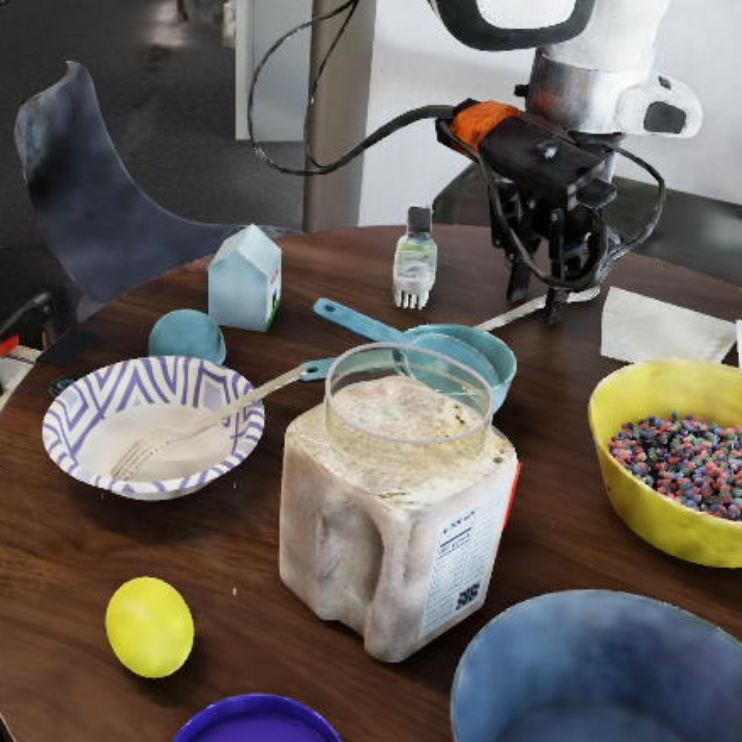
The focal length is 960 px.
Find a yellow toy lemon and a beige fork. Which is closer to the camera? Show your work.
Yellow toy lemon: pixel (132, 619), depth ≈ 50.8 cm
Beige fork: pixel (158, 434), depth ≈ 64.7 cm
Depths: 50.8 < 64.7
Closer to the camera: yellow toy lemon
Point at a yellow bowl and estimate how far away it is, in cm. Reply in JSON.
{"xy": [671, 382], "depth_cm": 69.8}
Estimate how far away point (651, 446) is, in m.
0.674
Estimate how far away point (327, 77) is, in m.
2.244
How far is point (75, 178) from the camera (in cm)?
203.7
